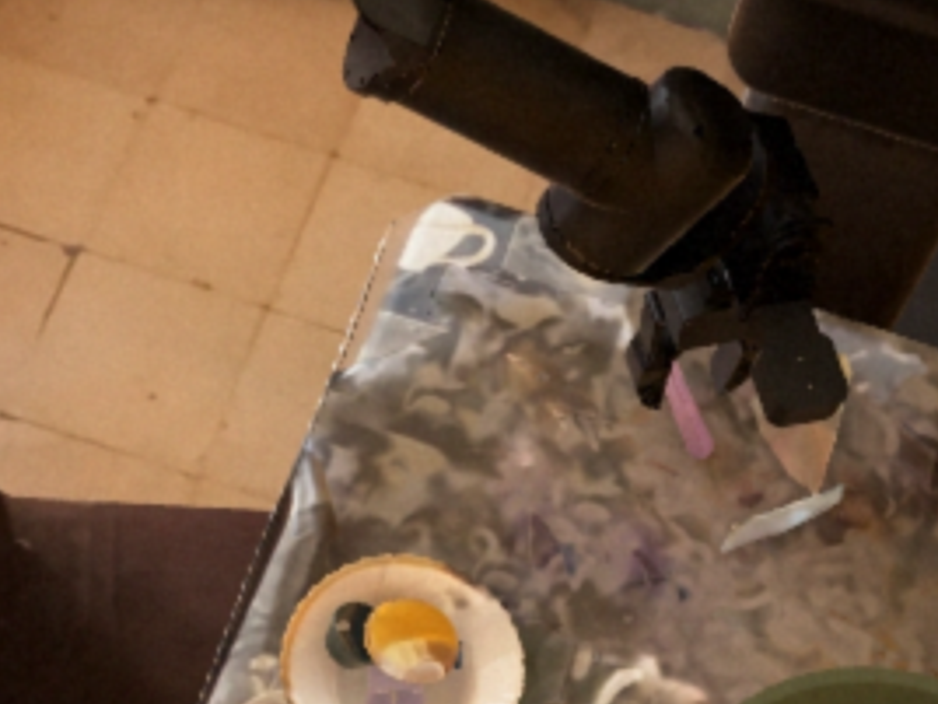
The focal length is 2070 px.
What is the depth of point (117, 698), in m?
1.654
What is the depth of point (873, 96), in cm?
144.3
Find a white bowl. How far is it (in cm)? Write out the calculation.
Position in the image: (495, 677)
Edges: (283, 643), (521, 691)
Span in pixels = sqrt((521 - 283)^2 + (691 - 643)^2) = 243 px
Physical span ≈ 15.6 cm
Distance from the camera = focal length * physical span / span in pixels = 2070 * 15.6 / 243 = 132.9 cm
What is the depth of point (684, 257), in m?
1.273
